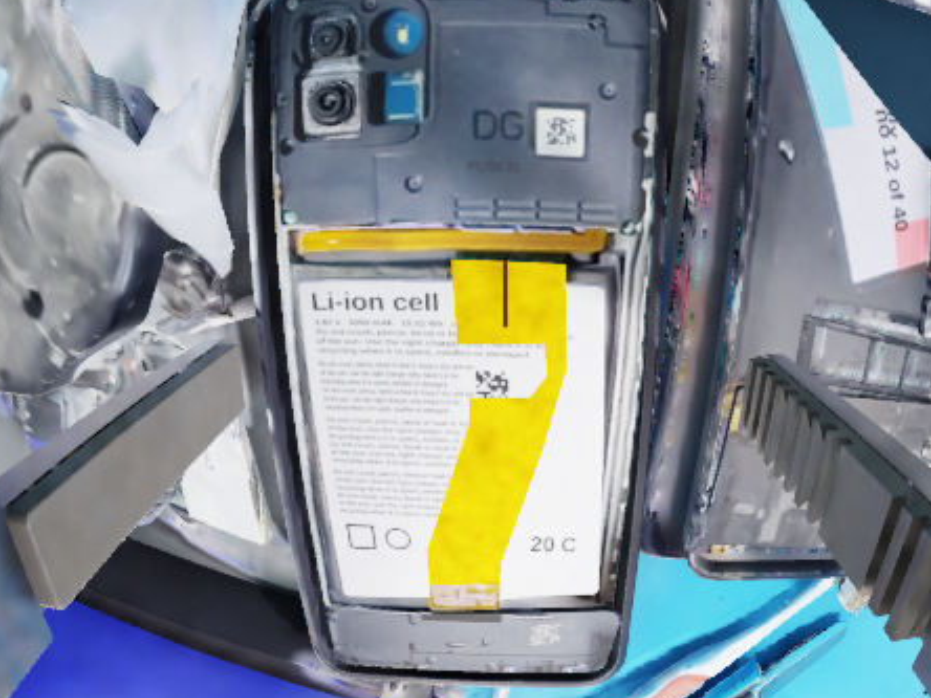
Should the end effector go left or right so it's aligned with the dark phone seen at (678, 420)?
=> That's right.
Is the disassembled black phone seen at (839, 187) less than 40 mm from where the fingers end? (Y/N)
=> N
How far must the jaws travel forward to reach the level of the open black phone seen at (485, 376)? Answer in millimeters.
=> Around 28 mm to go.
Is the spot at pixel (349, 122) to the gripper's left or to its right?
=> I'm going with left.
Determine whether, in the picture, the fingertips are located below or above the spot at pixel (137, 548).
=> In the picture, the fingertips are above the spot at pixel (137, 548).
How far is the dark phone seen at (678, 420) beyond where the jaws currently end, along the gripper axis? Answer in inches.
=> About 1.2 in.
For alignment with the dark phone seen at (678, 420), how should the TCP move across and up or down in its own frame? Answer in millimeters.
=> It's 39 mm right and 19 mm down in the gripper's frame.
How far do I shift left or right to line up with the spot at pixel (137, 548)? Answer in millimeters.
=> 120 mm left, approximately.
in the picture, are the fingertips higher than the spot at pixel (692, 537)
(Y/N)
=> Y.
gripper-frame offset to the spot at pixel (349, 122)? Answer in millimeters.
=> The fingertips will meet the spot at pixel (349, 122) after a gripper-frame move of 27 mm left, 42 mm up and 25 mm forward.
